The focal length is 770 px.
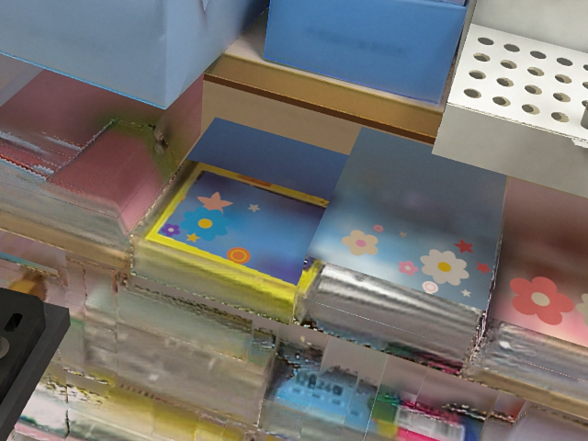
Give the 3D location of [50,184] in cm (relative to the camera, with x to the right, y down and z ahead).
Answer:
(-22.9, -3.4, 71.9)

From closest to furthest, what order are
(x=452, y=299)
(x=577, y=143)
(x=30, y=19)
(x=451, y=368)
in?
(x=577, y=143) < (x=30, y=19) < (x=452, y=299) < (x=451, y=368)

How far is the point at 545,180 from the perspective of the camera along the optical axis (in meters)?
0.491

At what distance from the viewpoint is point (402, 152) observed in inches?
30.52

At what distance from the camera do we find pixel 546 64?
531 mm

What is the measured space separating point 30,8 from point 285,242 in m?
0.314

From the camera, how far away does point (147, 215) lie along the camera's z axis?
71.4 cm

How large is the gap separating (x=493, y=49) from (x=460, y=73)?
50 mm

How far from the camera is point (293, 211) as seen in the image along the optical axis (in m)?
0.744

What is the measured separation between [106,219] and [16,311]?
0.395m

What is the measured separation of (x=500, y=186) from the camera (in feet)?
2.476

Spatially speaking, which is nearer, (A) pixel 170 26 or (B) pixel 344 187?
(A) pixel 170 26

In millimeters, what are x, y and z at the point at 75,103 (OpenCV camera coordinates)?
(-215, -115, 754)

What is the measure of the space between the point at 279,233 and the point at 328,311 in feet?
0.295

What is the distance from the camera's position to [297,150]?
2.688 feet

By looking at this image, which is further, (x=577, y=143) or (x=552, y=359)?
(x=552, y=359)

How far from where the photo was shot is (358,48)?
539 millimetres
